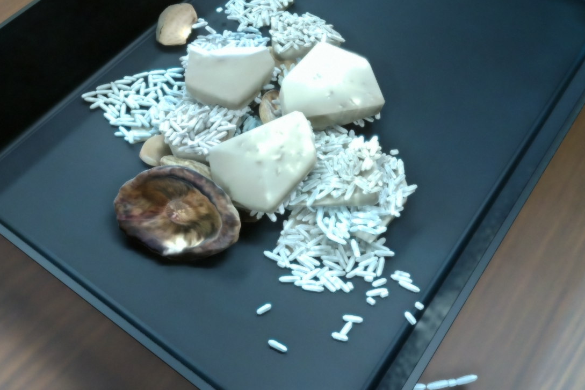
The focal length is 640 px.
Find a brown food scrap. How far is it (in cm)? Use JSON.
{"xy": [149, 203], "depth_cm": 23.3}
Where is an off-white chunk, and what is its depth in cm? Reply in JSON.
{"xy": [217, 84], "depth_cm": 25.0}
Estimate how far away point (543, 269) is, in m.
0.229
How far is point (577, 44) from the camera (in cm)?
28.9
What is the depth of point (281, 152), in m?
0.224
